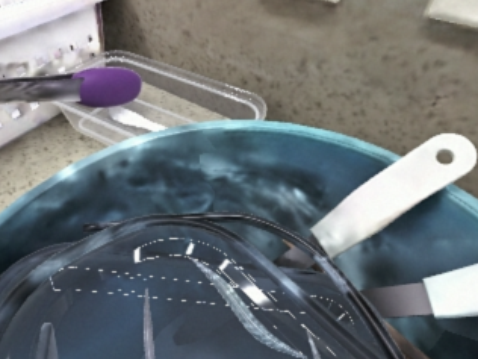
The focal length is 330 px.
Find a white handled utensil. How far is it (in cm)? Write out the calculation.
Position in the image: (377, 200)
Endpoints: (378, 174), (403, 212)
Apparent size = √((403 - 378)² + (212 - 174)²) = 45 px
Real size ≈ 2.2 cm
Depth = focal length × real size / apparent size = 330 × 2.2 / 45 = 16.1 cm
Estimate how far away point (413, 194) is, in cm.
16.1
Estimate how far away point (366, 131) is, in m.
0.288
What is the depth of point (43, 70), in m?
0.337
